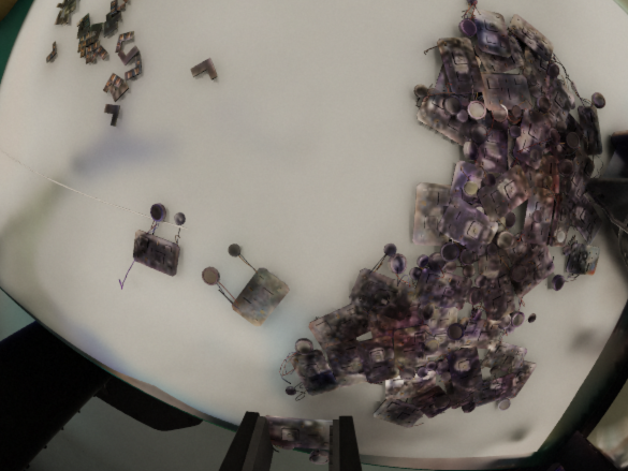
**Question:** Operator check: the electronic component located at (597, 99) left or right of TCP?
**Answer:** Right.

